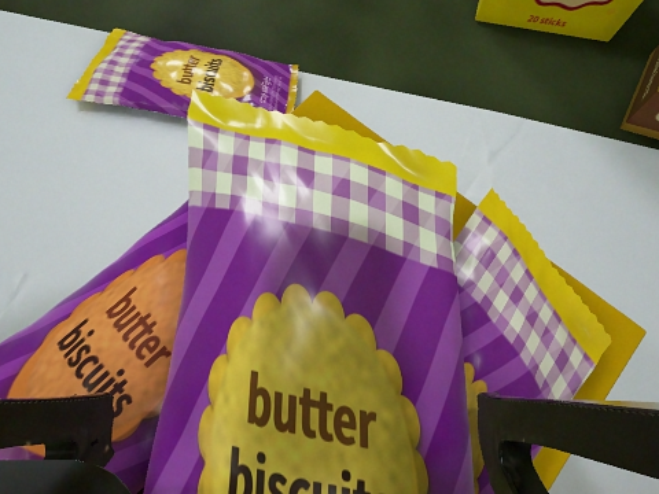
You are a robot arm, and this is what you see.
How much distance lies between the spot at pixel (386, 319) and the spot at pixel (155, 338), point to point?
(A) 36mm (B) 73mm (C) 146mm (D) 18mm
(B)
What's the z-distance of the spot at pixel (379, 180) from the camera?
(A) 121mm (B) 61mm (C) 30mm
(A)
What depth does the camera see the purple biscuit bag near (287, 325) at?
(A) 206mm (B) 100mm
(B)
